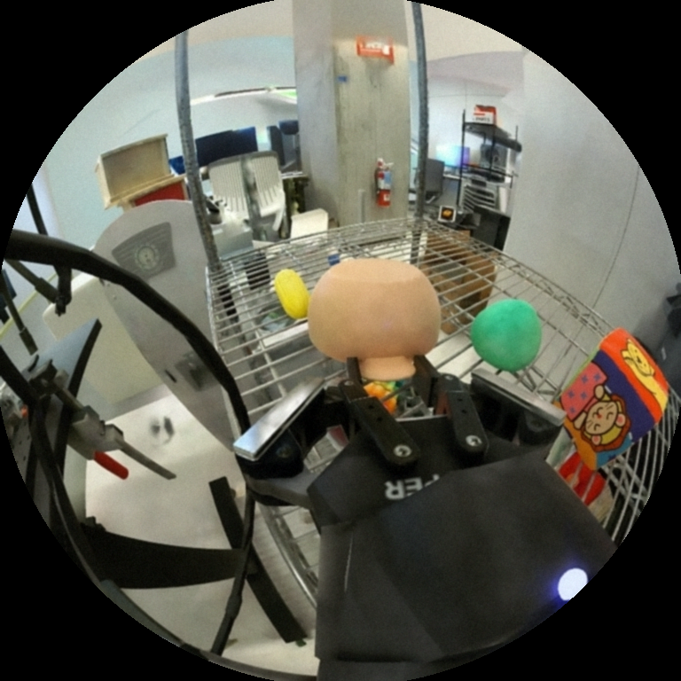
1. From where this photo was taken, how far away is the wooden chest located at 144,172?
0.321 meters
2. Camera-to-bowl located at 346,298 range?
0.161 meters
3. What's the camera depth reading for the yellow toy corn located at 297,299?
0.229 meters
4. What depth does the camera see the green ball located at 514,344 at?
0.157 meters
